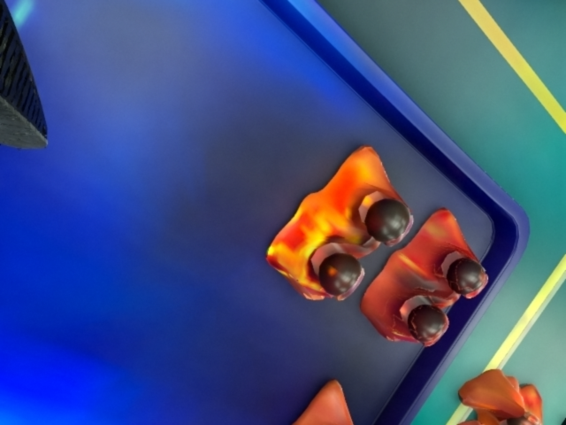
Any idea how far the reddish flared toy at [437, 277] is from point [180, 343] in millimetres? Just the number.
135

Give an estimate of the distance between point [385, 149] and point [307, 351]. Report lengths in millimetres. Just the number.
115

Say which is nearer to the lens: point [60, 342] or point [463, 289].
point [60, 342]

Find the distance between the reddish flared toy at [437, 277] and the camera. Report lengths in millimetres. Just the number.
309

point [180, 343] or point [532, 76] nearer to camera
point [180, 343]

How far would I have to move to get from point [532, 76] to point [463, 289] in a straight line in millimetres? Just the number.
130

